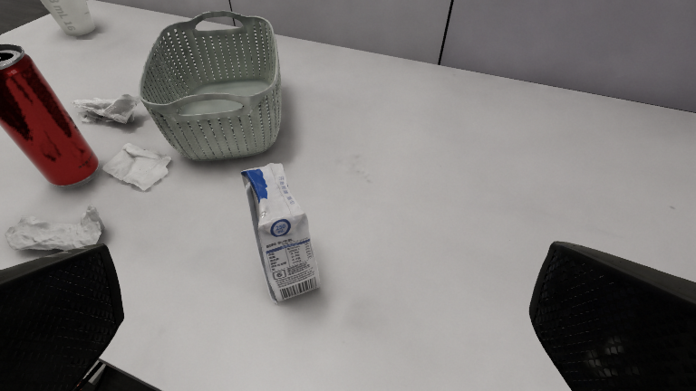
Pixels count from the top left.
What is the true 3D distance from the green basket seen at (238, 123) to the large crumpled white tissue seen at (34, 239)? Answer in m.
approx. 0.226m
Not the length, the width: how wide is the green basket seen at (238, 123)? Answer in m.
approx. 0.157m
